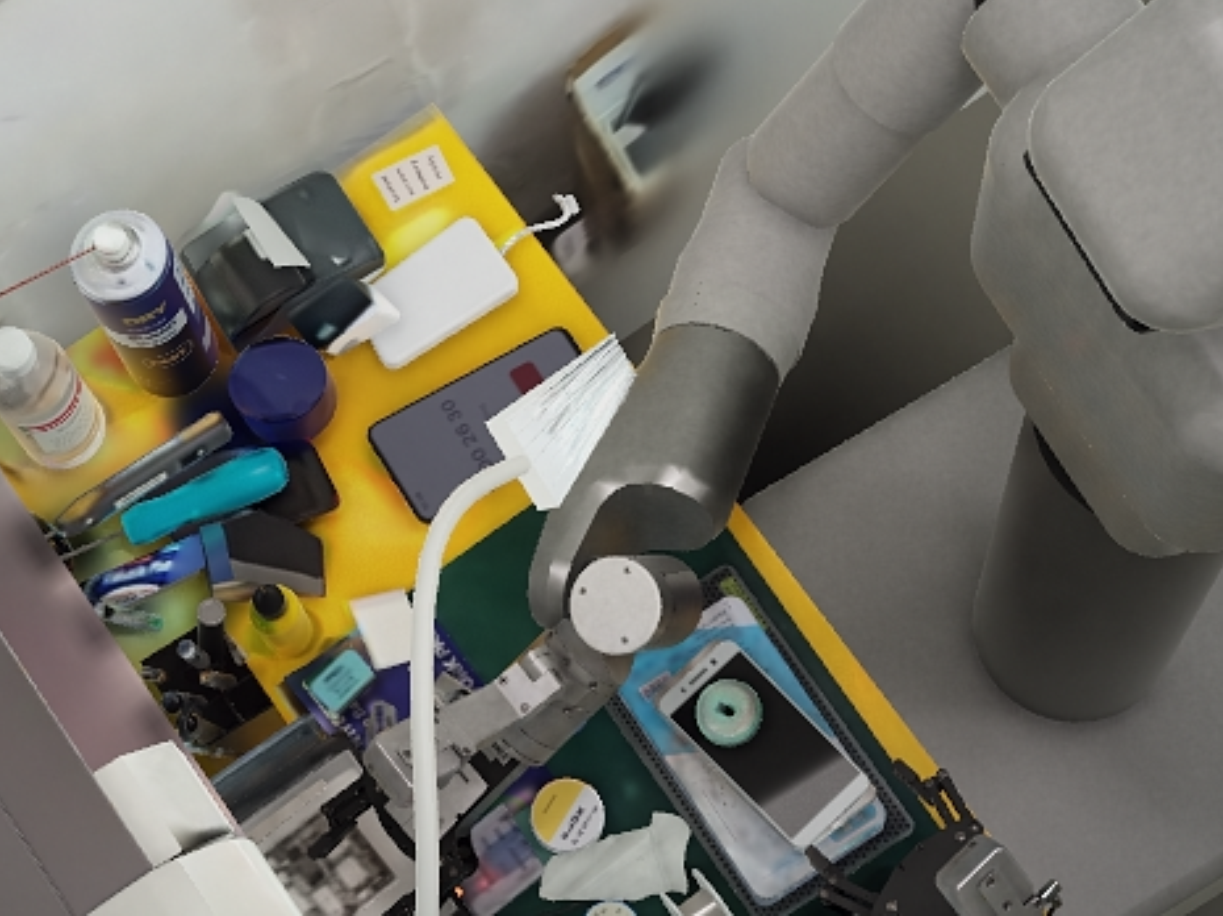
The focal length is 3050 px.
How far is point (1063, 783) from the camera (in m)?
2.519
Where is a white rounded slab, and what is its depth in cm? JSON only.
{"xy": [432, 290], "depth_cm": 214.4}
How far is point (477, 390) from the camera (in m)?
2.126
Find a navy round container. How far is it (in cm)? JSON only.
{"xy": [269, 404], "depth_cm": 208.6}
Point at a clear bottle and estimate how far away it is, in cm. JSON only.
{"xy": [61, 430], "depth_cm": 205.8}
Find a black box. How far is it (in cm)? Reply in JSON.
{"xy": [256, 296], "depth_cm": 209.6}
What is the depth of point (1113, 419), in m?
1.740
